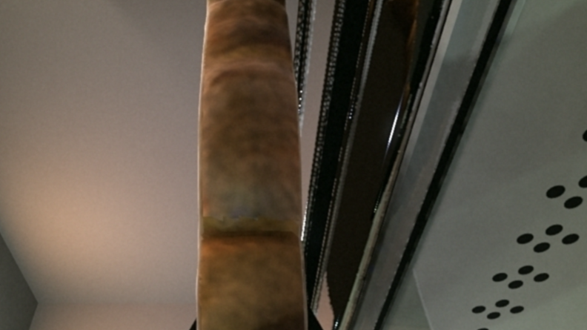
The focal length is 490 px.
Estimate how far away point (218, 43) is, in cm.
10.9
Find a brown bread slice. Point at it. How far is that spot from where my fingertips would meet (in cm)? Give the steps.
Where the fingertips would meet: at (256, 306), depth ~ 12.2 cm
Brown bread slice: at (239, 196), depth ~ 9.2 cm
Forward = object depth - fingertip depth = 9.2 - 12.2 = -3.0 cm
Right of the fingertips ~ -0.3 cm
Down from the fingertips ~ -2.5 cm
Distance = sqrt(forward**2 + right**2 + down**2) = sqrt((-3.0)**2 + (-0.3)**2 + (-2.5)**2) = 3.9 cm
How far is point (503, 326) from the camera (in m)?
0.144
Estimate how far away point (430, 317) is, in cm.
14.0
